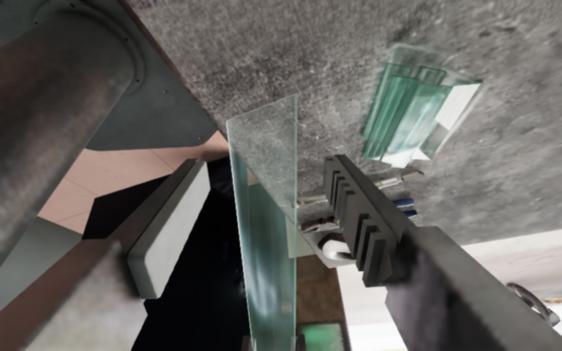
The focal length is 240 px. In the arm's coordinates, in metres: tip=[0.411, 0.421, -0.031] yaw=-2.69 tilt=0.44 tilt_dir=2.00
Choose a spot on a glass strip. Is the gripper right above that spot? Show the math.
Glass strip: pixel (259, 227)
Spot straight below the gripper: (267, 141)
Error right in the picture ≈ -0.005 m
Error up in the picture ≈ -0.030 m
Picture right, in the arm's axes = (cos(yaw), sin(yaw)) = (cos(-2.69), sin(-2.69)) = (-0.900, -0.436)
Picture up, in the arm's axes = (-sin(yaw), cos(yaw)) = (0.436, -0.900)
Move = error right × picture right + error up × picture up = -0.005 × (-0.900, -0.436) + (-0.030) × (0.436, -0.900) = (-0.009, 0.029) m
Goal = tip + move = (0.411, 0.421) + (-0.009, 0.029) = (0.402, 0.450) m
Length of the move = √((-0.009)² + 0.029²) = 0.030 m
Lined up (within 0.02 m)? 0.030 ≥ 0.02, so no
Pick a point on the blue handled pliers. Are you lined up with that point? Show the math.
Blue handled pliers: pixel (320, 225)
Spot straight below the gripper: (267, 141)
Error right in the picture ≈ 0.081 m
Error up in the picture ≈ -0.299 m
Picture right, in the arm's axes = (cos(yaw), sin(yaw)) = (cos(-2.69), sin(-2.69)) = (-0.900, -0.436)
Picture up, in the arm's axes = (-sin(yaw), cos(yaw)) = (0.436, -0.900)
Move = error right × picture right + error up × picture up = 0.081 × (-0.900, -0.436) + (-0.299) × (0.436, -0.900) = (-0.203, 0.234) m
Goal = tip + move = (0.411, 0.421) + (-0.203, 0.234) = (0.208, 0.655) m
Length of the move = √((-0.203)² + 0.234²) = 0.310 m
Lined up (within 0.02 m)? 0.310 ≥ 0.02, so no
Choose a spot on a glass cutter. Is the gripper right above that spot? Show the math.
Glass cutter: pixel (384, 183)
Spot straight below the gripper: (267, 141)
Error right in the picture ≈ 0.153 m
Error up in the picture ≈ -0.192 m
Picture right, in the arm's axes = (cos(yaw), sin(yaw)) = (cos(-2.69), sin(-2.69)) = (-0.900, -0.436)
Picture up, in the arm's axes = (-sin(yaw), cos(yaw)) = (0.436, -0.900)
Move = error right × picture right + error up × picture up = 0.153 × (-0.900, -0.436) + (-0.192) × (0.436, -0.900) = (-0.221, 0.106) m
Goal = tip + move = (0.411, 0.421) + (-0.221, 0.106) = (0.190, 0.527) m
Length of the move = √((-0.221)² + 0.106²) = 0.245 m
Lined up (within 0.02 m)? 0.245 ≥ 0.02, so no
